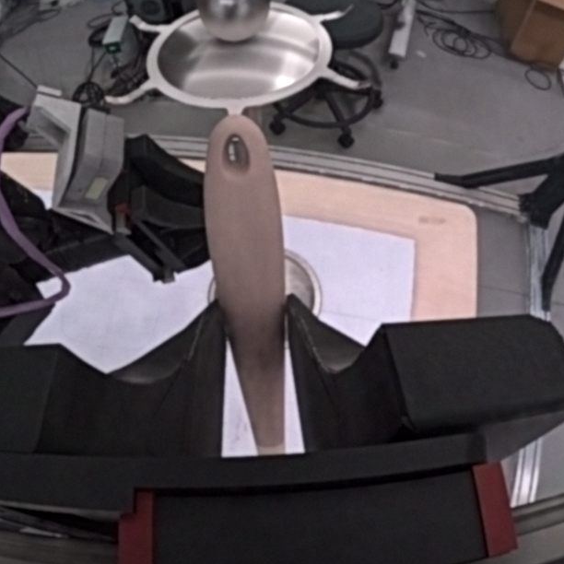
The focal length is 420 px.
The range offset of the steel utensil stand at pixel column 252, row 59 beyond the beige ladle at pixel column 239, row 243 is 0.05 metres.
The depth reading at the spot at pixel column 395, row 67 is 1.54 metres.
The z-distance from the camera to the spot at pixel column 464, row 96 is 1.53 metres.
